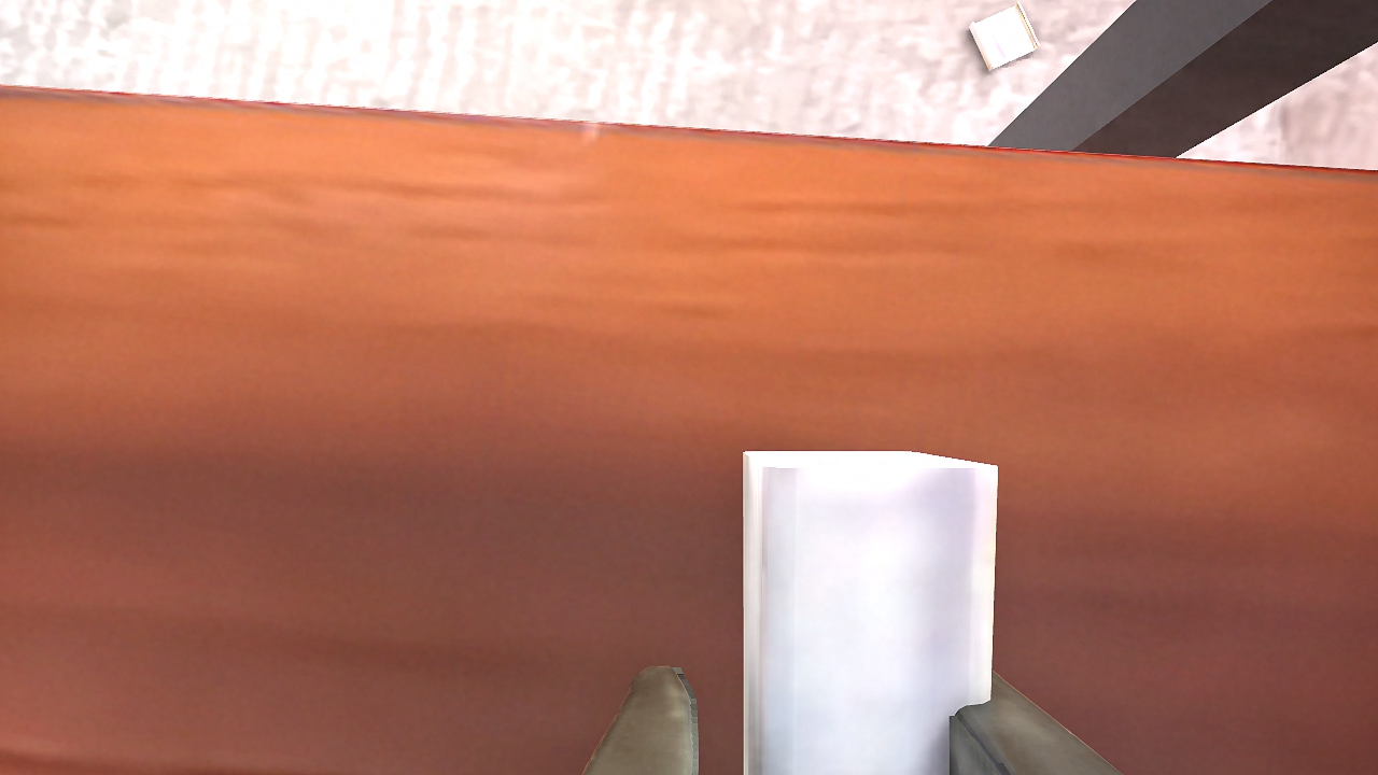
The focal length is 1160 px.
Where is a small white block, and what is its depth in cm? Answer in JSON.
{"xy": [1012, 26], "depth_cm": 106.1}
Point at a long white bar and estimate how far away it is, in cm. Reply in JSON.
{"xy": [848, 559], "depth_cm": 7.9}
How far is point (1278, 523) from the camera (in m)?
0.158
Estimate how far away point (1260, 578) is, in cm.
15.8
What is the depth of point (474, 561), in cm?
15.9
